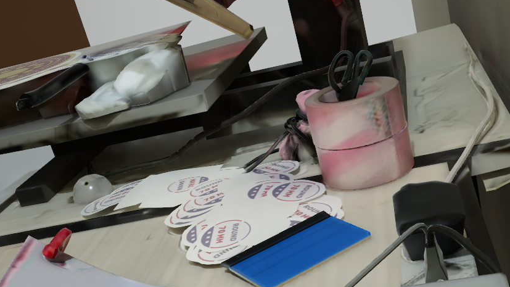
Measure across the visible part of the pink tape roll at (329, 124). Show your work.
True size ~ 11.3 cm
Edges: (308, 125), (402, 102)
Apparent size = sqrt((402 - 308)**2 + (125 - 102)**2) = 97 px
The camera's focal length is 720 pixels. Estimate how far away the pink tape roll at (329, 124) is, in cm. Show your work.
Depth = focal length * true size / apparent size = 720 * 11.3 / 97 = 83.9 cm
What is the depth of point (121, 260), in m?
0.836
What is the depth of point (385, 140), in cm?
83.2
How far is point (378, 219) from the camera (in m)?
0.765
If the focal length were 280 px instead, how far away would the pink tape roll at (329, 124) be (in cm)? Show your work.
Depth = focal length * true size / apparent size = 280 * 11.3 / 97 = 32.6 cm
